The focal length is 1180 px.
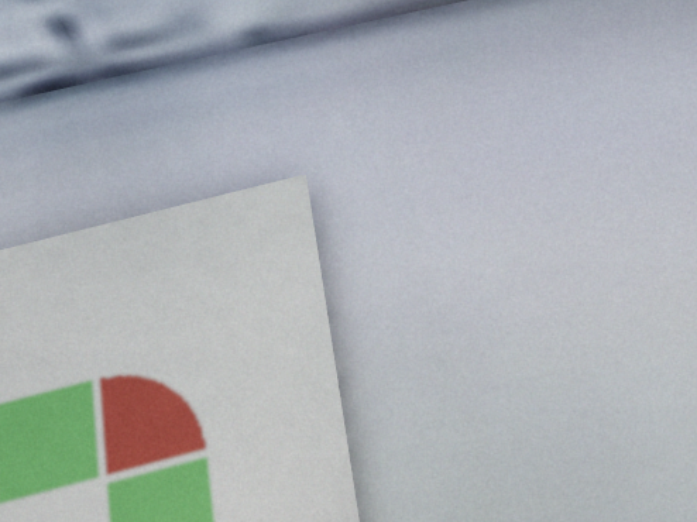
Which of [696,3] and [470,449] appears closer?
[470,449]

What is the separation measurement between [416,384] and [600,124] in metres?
0.041

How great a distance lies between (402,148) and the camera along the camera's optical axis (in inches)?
5.75

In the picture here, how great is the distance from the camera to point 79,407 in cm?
13.2

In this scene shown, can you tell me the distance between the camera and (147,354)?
13.4cm

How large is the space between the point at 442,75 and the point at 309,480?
0.055m

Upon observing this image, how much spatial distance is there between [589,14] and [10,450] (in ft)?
0.294

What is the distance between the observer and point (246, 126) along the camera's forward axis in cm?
14.8

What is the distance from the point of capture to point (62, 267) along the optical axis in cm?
13.9

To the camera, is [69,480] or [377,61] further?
[377,61]

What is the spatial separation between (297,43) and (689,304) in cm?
5.9

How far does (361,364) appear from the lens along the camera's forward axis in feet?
0.447

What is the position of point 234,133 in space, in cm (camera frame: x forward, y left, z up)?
(14.8, 1.4, 1.6)

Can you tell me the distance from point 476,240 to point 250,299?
0.028 metres

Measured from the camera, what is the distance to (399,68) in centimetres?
15.0

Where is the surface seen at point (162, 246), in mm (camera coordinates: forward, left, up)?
(139, 22, 2)

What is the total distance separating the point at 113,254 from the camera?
0.139 meters

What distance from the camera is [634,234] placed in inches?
5.56

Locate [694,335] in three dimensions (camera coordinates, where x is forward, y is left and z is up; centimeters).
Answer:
(13.6, -4.0, -0.9)
